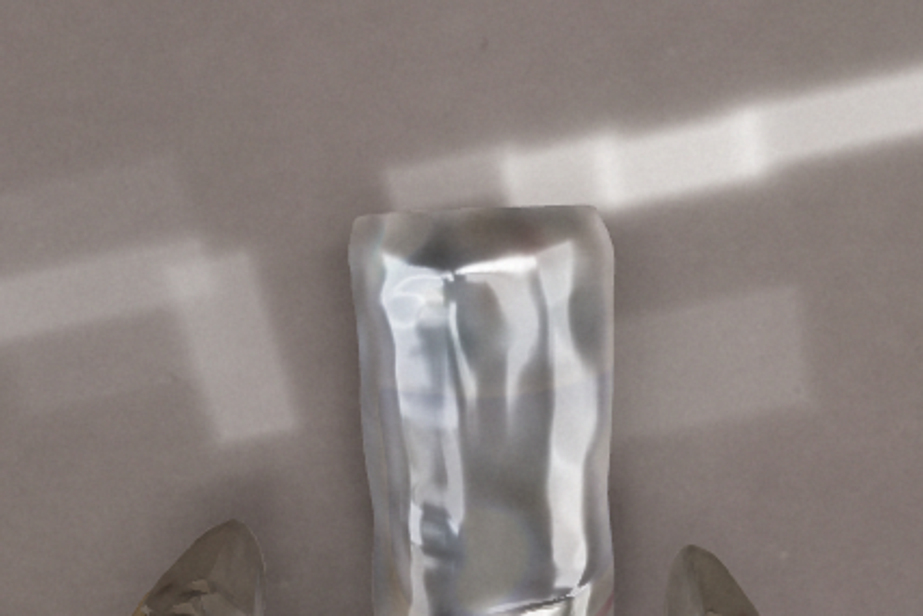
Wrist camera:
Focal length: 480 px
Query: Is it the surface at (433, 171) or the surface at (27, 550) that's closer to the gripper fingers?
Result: surface at (433, 171)
